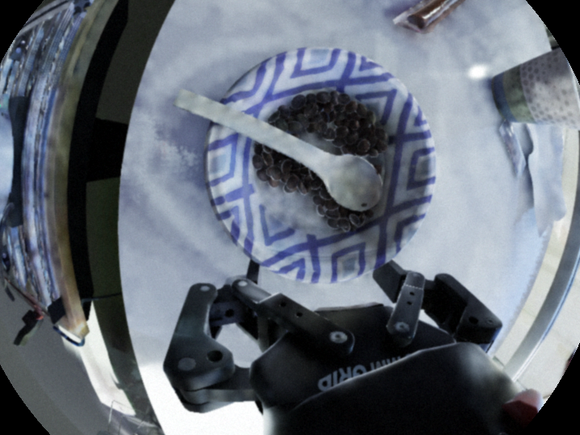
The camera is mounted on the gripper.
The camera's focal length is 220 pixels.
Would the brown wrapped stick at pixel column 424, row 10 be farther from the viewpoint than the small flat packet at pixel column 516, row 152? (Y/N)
N.
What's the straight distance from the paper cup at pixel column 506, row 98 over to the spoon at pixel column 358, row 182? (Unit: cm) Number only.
21.1
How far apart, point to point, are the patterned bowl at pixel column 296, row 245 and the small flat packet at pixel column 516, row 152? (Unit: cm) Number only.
28.6
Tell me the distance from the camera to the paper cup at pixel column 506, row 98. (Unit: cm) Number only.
13.1
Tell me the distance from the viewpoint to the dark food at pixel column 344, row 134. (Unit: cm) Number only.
14.2
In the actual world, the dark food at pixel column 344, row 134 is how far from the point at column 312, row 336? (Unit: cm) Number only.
12.6
